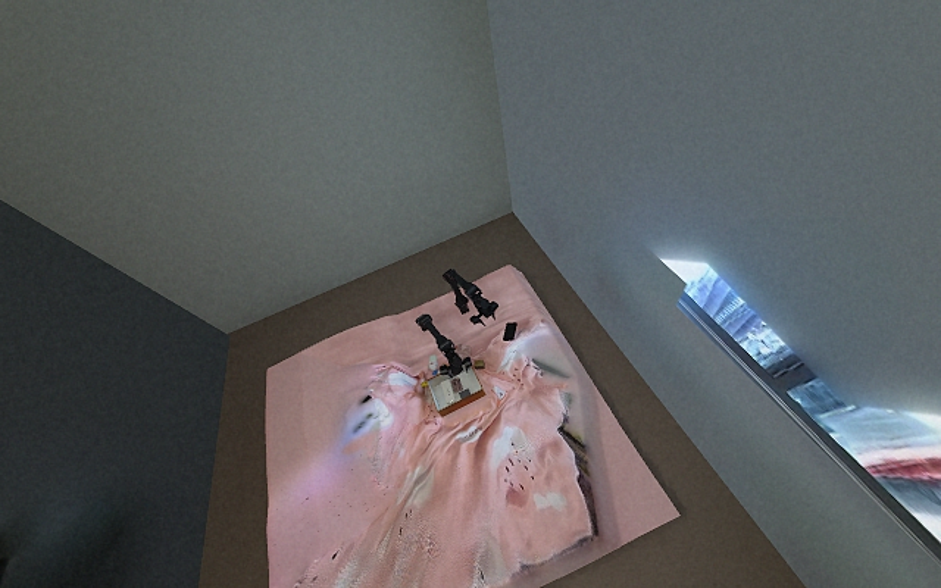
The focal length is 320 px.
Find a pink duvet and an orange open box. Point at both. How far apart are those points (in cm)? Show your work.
Pink duvet: pixel (525, 310), depth ≈ 217.5 cm
Orange open box: pixel (437, 391), depth ≈ 200.8 cm
Offset across the image ≈ 76.1 cm
Depth offset = 217.5 - 200.8 = 16.7 cm
Distance = √(offset across the image² + depth offset²) = √(76.1² + 16.7²) = 77.9 cm
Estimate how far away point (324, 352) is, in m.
2.242
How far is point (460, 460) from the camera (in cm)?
171.5
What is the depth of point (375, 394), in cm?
189.4
